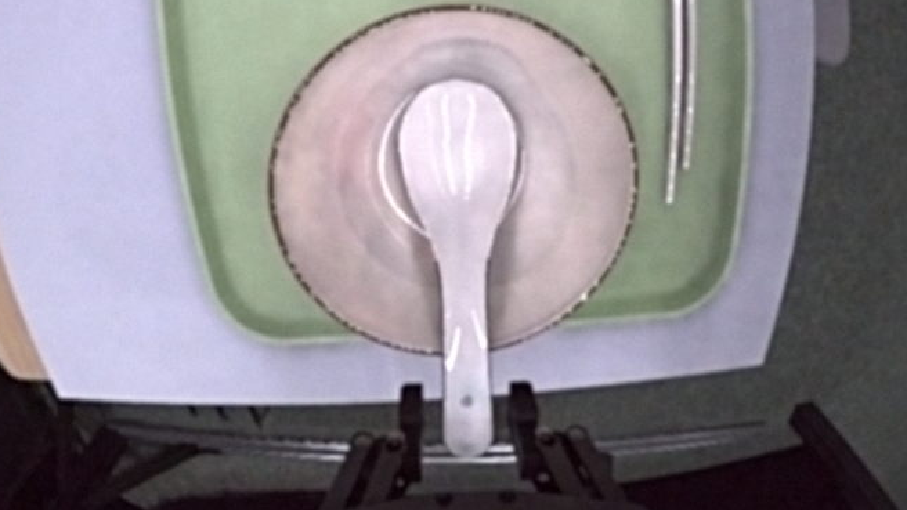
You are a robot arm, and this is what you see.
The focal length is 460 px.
Q: Estimate how far the white chopstick at <675, 100> sits to the left or right of the gripper tips. Answer in centimetres.
A: Right by 9.5 centimetres
Q: I need to know whether the white soup spoon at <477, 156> is less than 6 centimetres from the hand's fingertips. Yes or no?
A: No
Q: How far off is pixel <295, 195> from the hand's fingertips, in centimetres?
A: 9.4 centimetres
Q: Work out whether, in its camera frame, the gripper shifts up or down to point straight at pixel <470, 14>.
A: Up
Q: How far forward must the end effector still travel before its fingertips come level with the white chopstick at <675, 100>, in centimetres?
A: 6.7 centimetres
Q: How far should I advance the hand so its fingertips are level with pixel <470, 14>, in centimetres?
A: 0.7 centimetres
